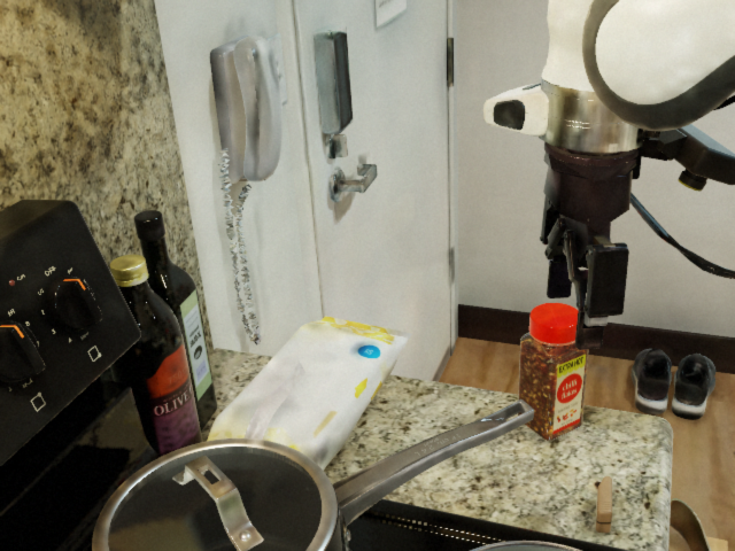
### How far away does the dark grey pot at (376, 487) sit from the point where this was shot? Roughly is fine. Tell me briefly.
From the viewpoint of this photo, the dark grey pot at (376, 487) is 25 in away.

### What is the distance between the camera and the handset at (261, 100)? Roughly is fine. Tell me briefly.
The camera sees the handset at (261, 100) at a depth of 42 in.

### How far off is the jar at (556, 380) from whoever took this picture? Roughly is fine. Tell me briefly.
Seen from the camera, the jar at (556, 380) lies at a depth of 35 in.

